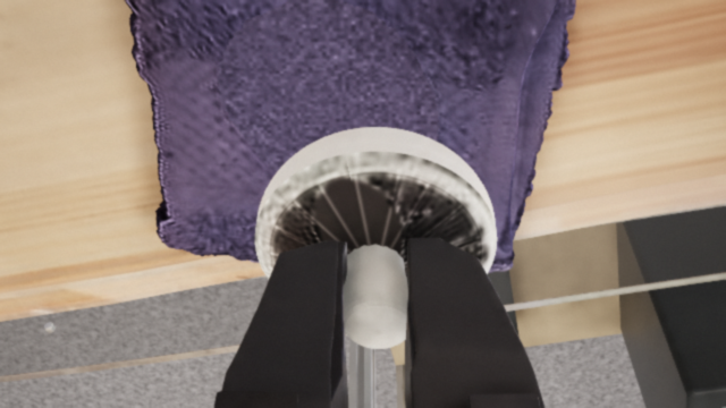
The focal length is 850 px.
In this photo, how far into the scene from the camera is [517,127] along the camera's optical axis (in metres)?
0.215

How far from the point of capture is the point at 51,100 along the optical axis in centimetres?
22.6

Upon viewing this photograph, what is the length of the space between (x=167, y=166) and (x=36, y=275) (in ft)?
0.229

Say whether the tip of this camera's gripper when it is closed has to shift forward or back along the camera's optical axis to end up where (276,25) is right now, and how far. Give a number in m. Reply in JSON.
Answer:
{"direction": "forward", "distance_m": 0.049}

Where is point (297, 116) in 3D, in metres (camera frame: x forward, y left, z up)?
(0.218, 0.017, 0.023)

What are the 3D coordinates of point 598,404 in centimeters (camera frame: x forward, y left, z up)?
(123.9, -34.4, -29.2)

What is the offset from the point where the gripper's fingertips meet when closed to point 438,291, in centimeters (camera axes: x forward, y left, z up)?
(-1.8, -1.0, 0.0)

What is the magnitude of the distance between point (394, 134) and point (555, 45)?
0.254ft

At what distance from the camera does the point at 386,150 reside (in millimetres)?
144

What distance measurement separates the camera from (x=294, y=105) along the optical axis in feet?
0.709

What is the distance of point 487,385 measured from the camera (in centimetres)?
11.9

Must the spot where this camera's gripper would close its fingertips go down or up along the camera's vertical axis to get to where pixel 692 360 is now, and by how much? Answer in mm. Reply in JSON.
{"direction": "down", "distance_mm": 118}

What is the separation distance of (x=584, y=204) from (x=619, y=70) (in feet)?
0.145

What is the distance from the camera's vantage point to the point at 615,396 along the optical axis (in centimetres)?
122.8

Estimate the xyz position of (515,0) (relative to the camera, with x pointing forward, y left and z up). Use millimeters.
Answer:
(194, -35, 47)

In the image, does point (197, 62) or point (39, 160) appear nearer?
point (197, 62)

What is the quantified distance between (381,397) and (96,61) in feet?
3.496

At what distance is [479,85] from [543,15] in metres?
0.023

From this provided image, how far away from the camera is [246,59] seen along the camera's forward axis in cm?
20.7

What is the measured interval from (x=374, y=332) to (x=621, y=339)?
108.4 cm

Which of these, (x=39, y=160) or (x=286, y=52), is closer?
(x=286, y=52)

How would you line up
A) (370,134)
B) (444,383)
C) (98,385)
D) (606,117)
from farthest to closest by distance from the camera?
(98,385) → (606,117) → (370,134) → (444,383)

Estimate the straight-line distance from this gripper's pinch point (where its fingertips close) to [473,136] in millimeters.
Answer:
77

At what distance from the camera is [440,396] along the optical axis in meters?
0.118

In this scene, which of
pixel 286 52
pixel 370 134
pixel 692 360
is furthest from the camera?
pixel 692 360

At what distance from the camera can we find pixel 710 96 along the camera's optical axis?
225mm

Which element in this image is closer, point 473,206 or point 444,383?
point 444,383
